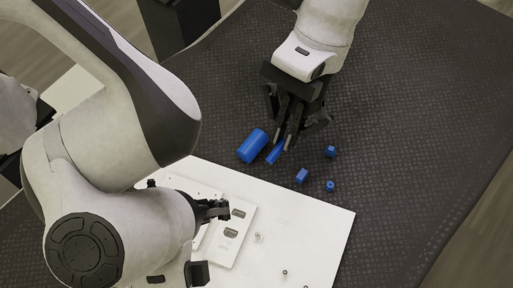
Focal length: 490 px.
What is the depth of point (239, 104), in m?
0.960
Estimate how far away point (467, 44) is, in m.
1.003
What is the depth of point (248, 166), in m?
0.896
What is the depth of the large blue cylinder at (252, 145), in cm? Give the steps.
Actual size ≈ 6.5 cm
Edge pixels: (241, 159), (264, 132)
Apparent size = sqrt((264 - 241)^2 + (159 - 132)^2) = 35 px
Depth = focal length * actual size / apparent size = 490 * 6.5 / 35 = 91.0 cm
